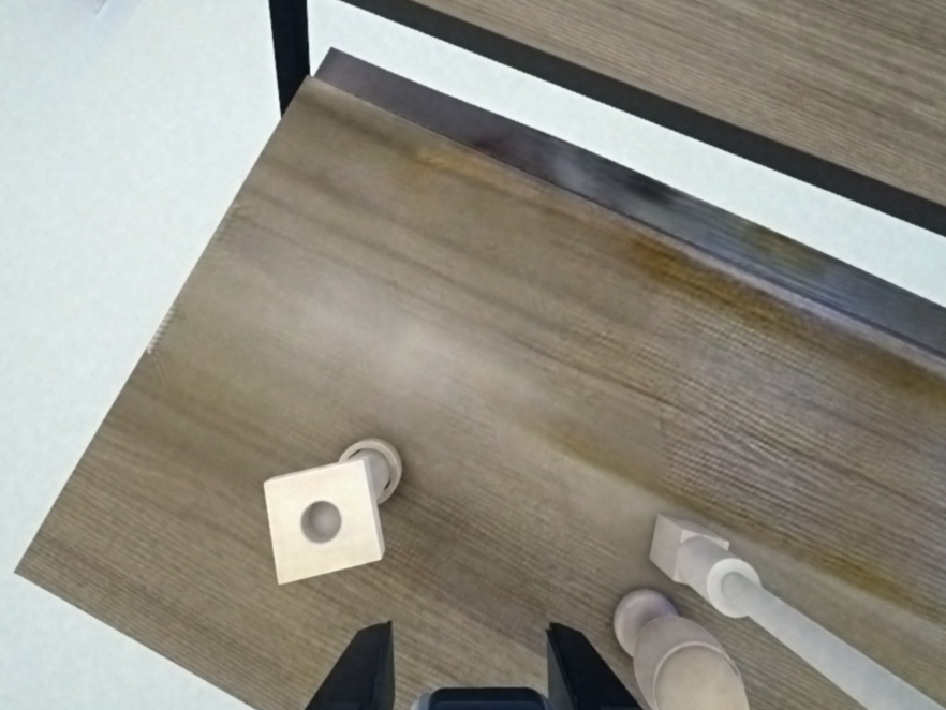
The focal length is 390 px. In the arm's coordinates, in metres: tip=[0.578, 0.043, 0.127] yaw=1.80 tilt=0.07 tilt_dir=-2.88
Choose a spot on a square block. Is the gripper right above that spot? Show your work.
Square block: pixel (351, 478)
Where the gripper would land: (464, 521)
Error right in the image ≈ -0.052 m
Error up in the image ≈ 0.051 m
Image right, in the arm's axes = (cos(yaw), sin(yaw)) = (cos(1.80), sin(1.80)) = (-0.227, 0.974)
Image up, in the arm's axes = (-sin(yaw), cos(yaw)) = (-0.974, -0.227)
Move = error right × image right + error up × image up = -0.052 × (-0.227, 0.974) + 0.051 × (-0.974, -0.227) = (-0.038, -0.062) m
Target = tip + move = (0.578, 0.043) + (-0.038, -0.062) = (0.540, -0.019) m
Distance to move = √((-0.038)² + (-0.062)²) = 0.073 m
Lined up (within 0.02 m)? 0.073 ≥ 0.02, so no
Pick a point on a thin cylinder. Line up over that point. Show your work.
Thin cylinder: pixel (817, 652)
Where the gripper would land: (464, 521)
Error right in the image ≈ 0.134 m
Error up in the image ≈ -0.009 m
Image right, in the arm's axes = (cos(yaw), sin(yaw)) = (cos(1.80), sin(1.80)) = (-0.227, 0.974)
Image up, in the arm's axes = (-sin(yaw), cos(yaw)) = (-0.974, -0.227)
Move = error right × image right + error up × image up = 0.134 × (-0.227, 0.974) + (-0.009) × (-0.974, -0.227) = (-0.022, 0.133) m
Target = tip + move = (0.578, 0.043) + (-0.022, 0.133) = (0.556, 0.176) m
Distance to move = √((-0.022)² + 0.133²) = 0.135 m
Lined up already (within 0.02 m)? 0.135 ≥ 0.02, so no
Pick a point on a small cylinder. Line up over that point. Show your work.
Small cylinder: pixel (704, 566)
Where the gripper would land: (464, 521)
Error right in the image ≈ 0.127 m
Error up in the image ≈ -0.005 m
Image right, in the arm's axes = (cos(yaw), sin(yaw)) = (cos(1.80), sin(1.80)) = (-0.227, 0.974)
Image up, in the arm's axes = (-sin(yaw), cos(yaw)) = (-0.974, -0.227)
Move = error right × image right + error up × image up = 0.127 × (-0.227, 0.974) + (-0.005) × (-0.974, -0.227) = (-0.024, 0.125) m
Target = tip + move = (0.578, 0.043) + (-0.024, 0.125) = (0.554, 0.168) m
Distance to move = √((-0.024)² + 0.125²) = 0.127 m
Lined up already (within 0.02 m)? 0.127 ≥ 0.02, so no
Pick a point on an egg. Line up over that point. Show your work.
Egg: pixel (685, 686)
Where the gripper would land: (464, 521)
Error right in the image ≈ 0.105 m
Error up in the image ≈ -0.051 m
Image right, in the arm's axes = (cos(yaw), sin(yaw)) = (cos(1.80), sin(1.80)) = (-0.227, 0.974)
Image up, in the arm's axes = (-sin(yaw), cos(yaw)) = (-0.974, -0.227)
Move = error right × image right + error up × image up = 0.105 × (-0.227, 0.974) + (-0.051) × (-0.974, -0.227) = (0.026, 0.114) m
Target = tip + move = (0.578, 0.043) + (0.026, 0.114) = (0.604, 0.157) m
Distance to move = √(0.026² + 0.114²) = 0.117 m
Lined up already (within 0.02 m)? 0.117 ≥ 0.02, so no
